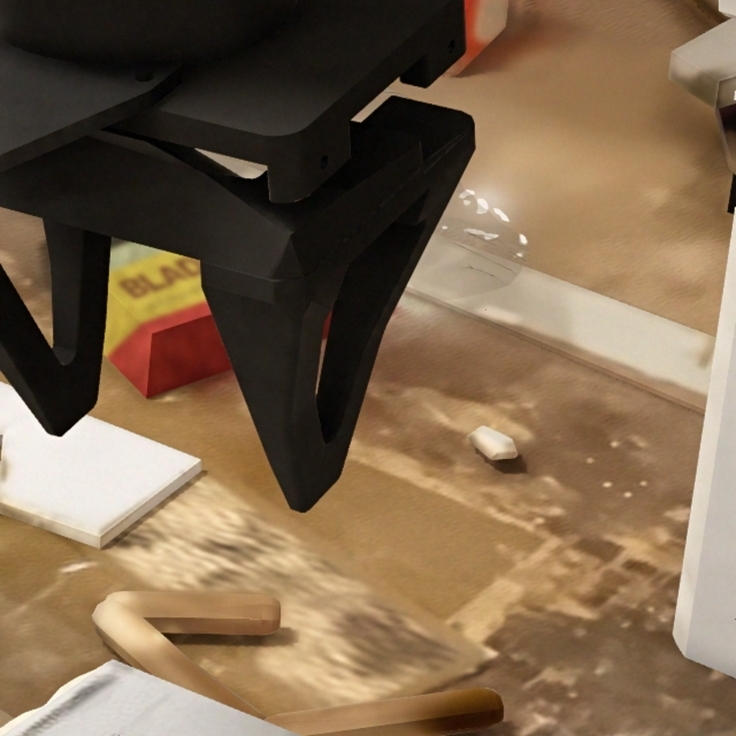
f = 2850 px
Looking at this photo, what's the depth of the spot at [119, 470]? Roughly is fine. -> About 0.90 m.
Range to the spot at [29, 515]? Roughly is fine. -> About 0.87 m.
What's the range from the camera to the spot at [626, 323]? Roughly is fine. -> About 1.03 m.
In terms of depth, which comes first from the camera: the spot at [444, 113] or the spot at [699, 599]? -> The spot at [444, 113].
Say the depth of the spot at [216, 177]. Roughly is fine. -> About 0.49 m.
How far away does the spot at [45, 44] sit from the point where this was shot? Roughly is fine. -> About 0.49 m.
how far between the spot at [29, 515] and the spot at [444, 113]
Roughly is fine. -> About 0.37 m.
